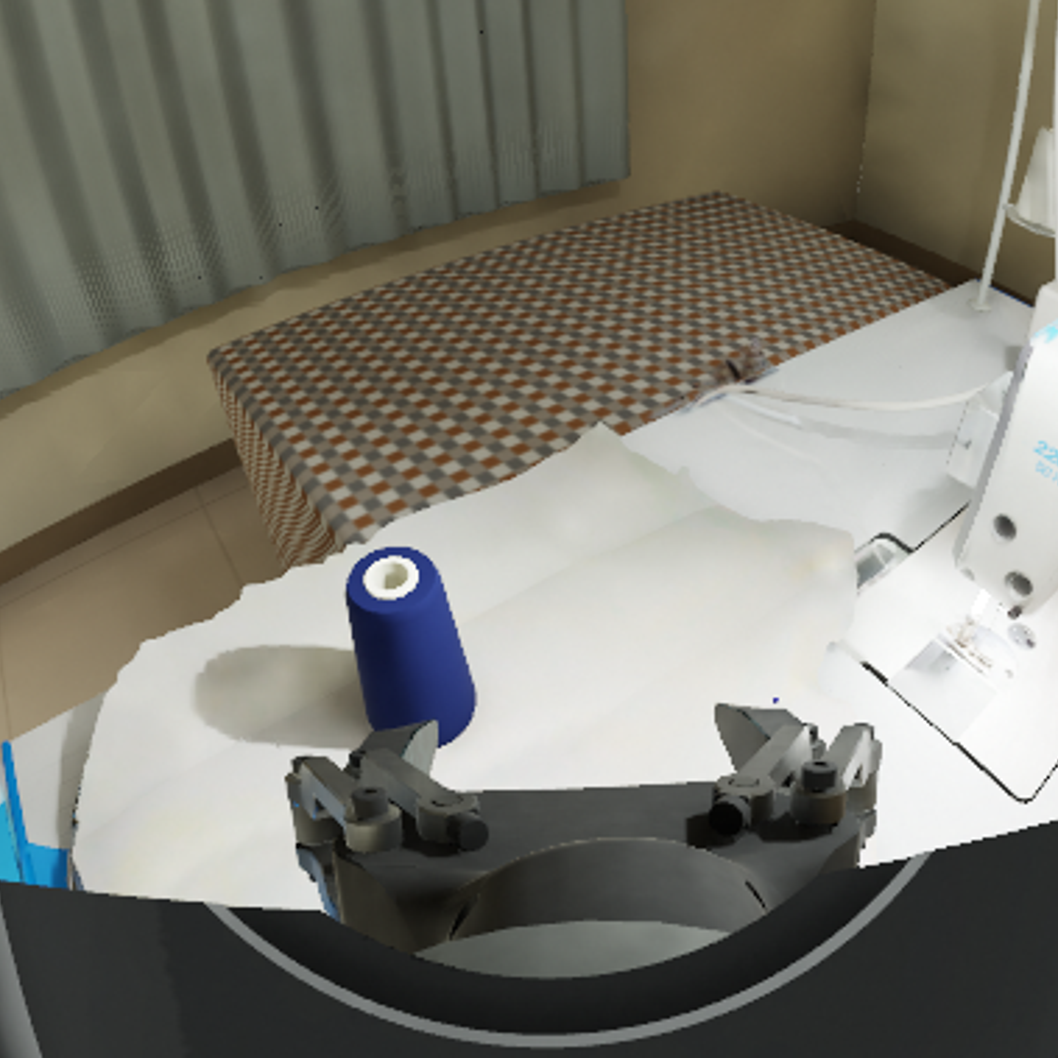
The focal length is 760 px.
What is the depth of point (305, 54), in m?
1.359
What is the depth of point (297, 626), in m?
0.439
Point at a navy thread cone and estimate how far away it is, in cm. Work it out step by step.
Position in the image: (392, 640)
Edge pixels: (354, 658), (460, 637)
Span in the image = sqrt((460 - 354)**2 + (658 - 637)**2) = 108 px
True span ~ 5.0 cm
Distance from the camera = focal length * true span / span in the image = 760 * 5.0 / 108 = 35.2 cm
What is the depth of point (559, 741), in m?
0.399
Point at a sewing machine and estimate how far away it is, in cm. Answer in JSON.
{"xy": [1053, 526], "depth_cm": 31.7}
